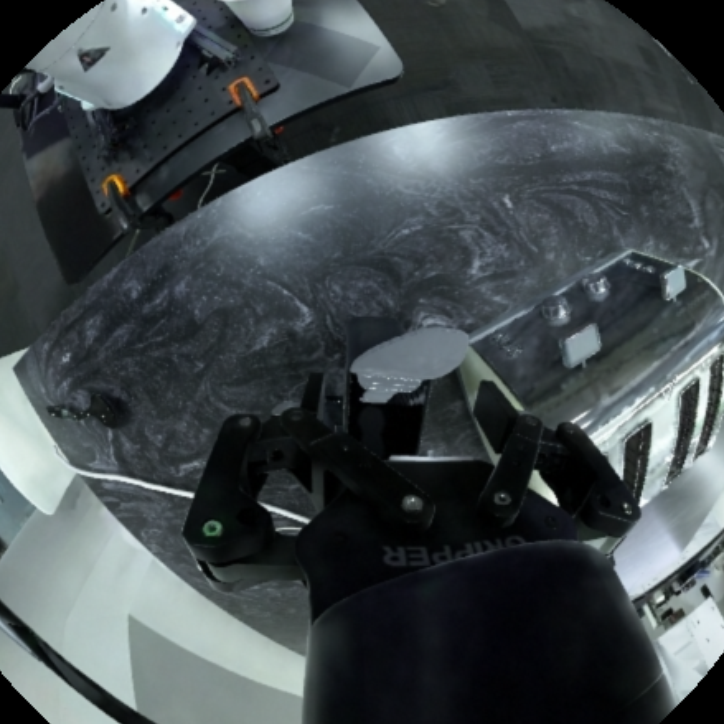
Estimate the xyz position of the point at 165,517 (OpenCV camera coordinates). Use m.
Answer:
(-0.349, 0.270, 0.434)

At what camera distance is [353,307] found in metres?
0.309

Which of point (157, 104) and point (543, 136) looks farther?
point (157, 104)

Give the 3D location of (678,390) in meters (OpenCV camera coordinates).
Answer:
(0.255, 0.016, 0.161)

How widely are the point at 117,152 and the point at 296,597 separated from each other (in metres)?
0.879

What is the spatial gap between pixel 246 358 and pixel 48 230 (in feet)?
1.541

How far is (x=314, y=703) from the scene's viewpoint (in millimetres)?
29

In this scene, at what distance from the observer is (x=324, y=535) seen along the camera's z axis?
0.069m

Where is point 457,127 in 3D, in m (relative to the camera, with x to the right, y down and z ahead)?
(0.093, -0.229, 0.239)

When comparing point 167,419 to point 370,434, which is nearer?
point 370,434

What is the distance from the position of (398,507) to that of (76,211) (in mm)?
587

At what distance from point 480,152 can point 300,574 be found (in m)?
0.346

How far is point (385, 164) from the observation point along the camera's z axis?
255mm

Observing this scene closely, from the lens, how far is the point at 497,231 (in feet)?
0.921

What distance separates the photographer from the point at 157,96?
0.251 m

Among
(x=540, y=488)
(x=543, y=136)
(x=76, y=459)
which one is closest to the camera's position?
(x=540, y=488)

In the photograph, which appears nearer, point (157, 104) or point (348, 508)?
point (348, 508)

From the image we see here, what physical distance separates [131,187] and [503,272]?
1.577 ft

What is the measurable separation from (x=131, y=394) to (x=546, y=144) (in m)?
0.581

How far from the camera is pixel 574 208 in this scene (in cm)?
26.7

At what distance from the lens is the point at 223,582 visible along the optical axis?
0.212 ft

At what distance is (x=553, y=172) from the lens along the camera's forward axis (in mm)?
252

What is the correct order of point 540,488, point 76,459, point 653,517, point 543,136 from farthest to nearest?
point 653,517, point 76,459, point 543,136, point 540,488
